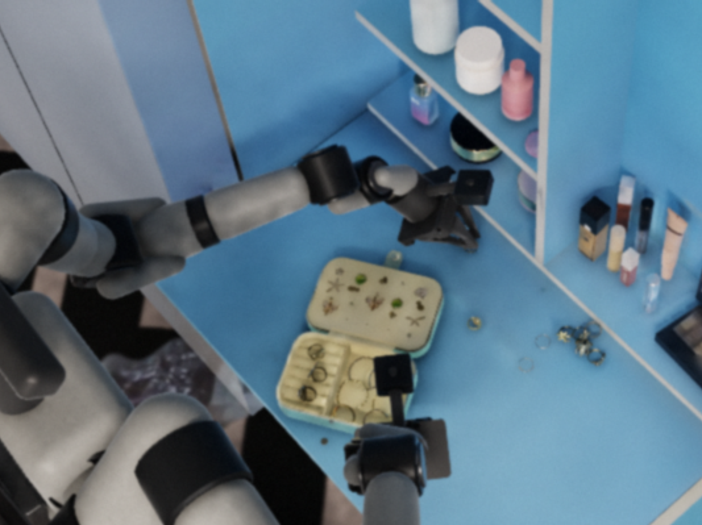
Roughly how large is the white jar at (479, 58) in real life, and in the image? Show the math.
True size ≈ 8.2 cm
Edges: (479, 26), (479, 94)
Apparent size = 94 − 26 = 68 px
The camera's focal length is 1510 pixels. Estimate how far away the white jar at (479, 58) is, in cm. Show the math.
Depth = focal length × true size ÷ apparent size = 1510 × 8.2 ÷ 68 = 182.1 cm
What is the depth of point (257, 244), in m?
2.015
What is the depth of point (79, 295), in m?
2.780
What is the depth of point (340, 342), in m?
1.905
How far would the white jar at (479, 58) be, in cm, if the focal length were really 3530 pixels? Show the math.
Depth = focal length × true size ÷ apparent size = 3530 × 8.2 ÷ 68 = 425.7 cm
